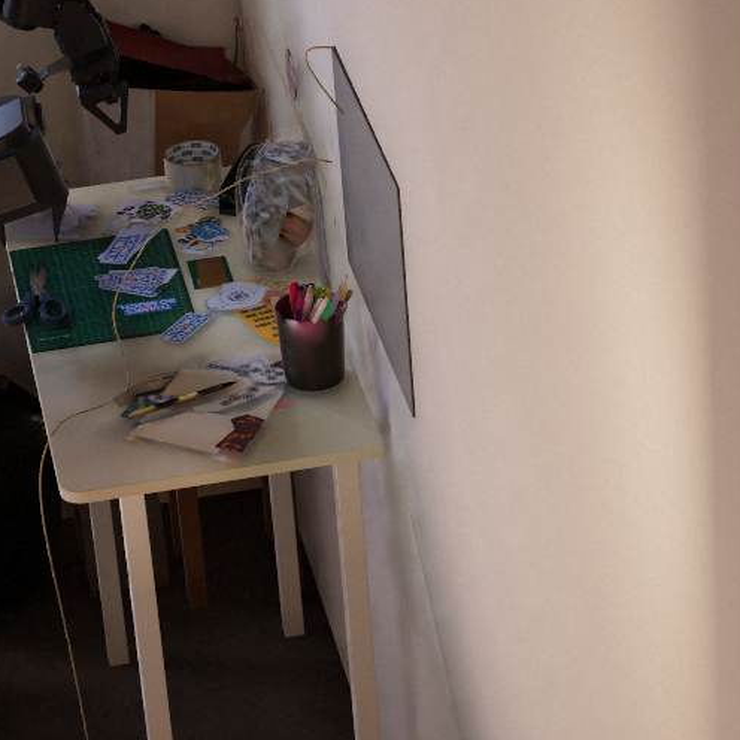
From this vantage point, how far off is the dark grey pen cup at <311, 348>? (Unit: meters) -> I'd say 4.31 m.
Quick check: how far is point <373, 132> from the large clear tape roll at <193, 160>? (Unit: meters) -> roughly 0.97 m
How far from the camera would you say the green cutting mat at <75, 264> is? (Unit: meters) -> It's 4.69 m away.
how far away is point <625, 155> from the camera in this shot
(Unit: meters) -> Maybe 2.66 m.
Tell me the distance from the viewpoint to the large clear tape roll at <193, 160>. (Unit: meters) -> About 4.93 m from the camera.
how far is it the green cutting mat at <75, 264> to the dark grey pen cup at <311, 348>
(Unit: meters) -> The distance is about 0.52 m.
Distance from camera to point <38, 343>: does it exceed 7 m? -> no
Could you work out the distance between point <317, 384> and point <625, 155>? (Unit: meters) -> I'd say 1.71 m.
